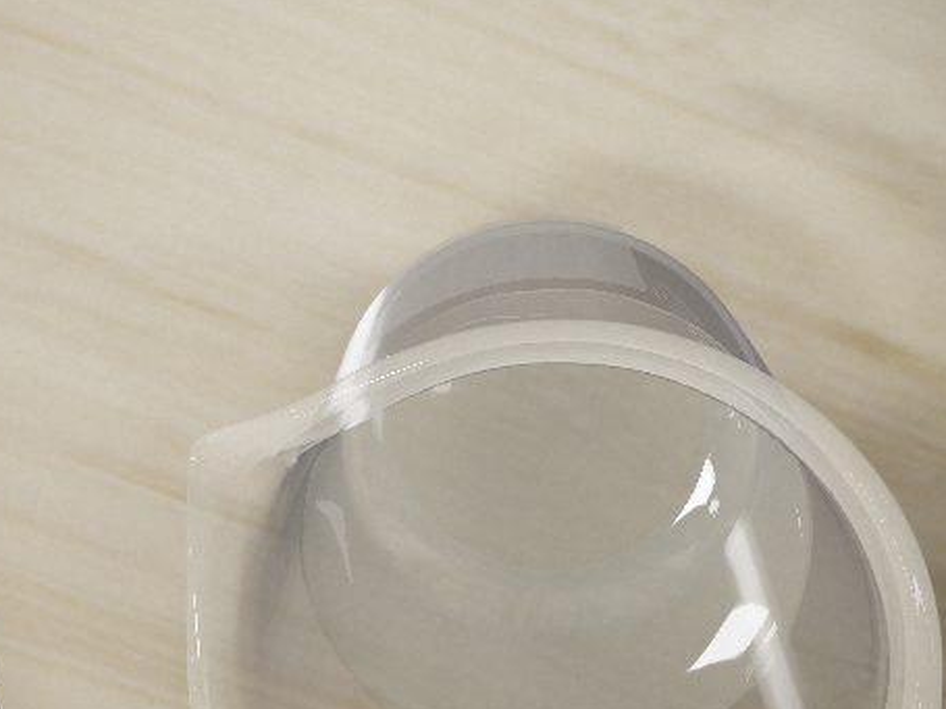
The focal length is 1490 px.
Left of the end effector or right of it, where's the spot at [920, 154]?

It's right for the spot at [920, 154].

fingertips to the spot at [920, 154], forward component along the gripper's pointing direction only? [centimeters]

That'd be 6 cm.

